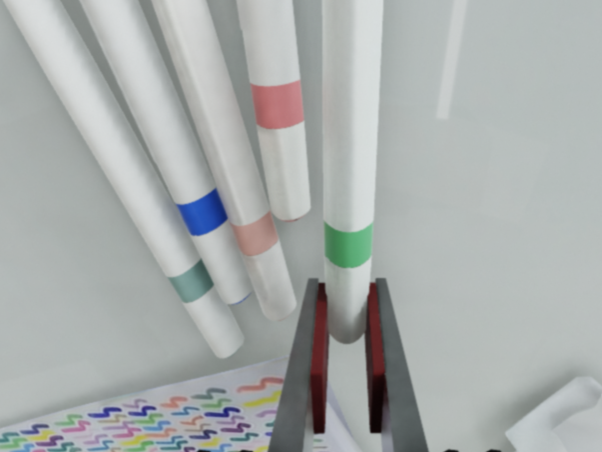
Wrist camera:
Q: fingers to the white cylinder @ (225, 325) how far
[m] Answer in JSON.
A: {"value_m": 0.049}
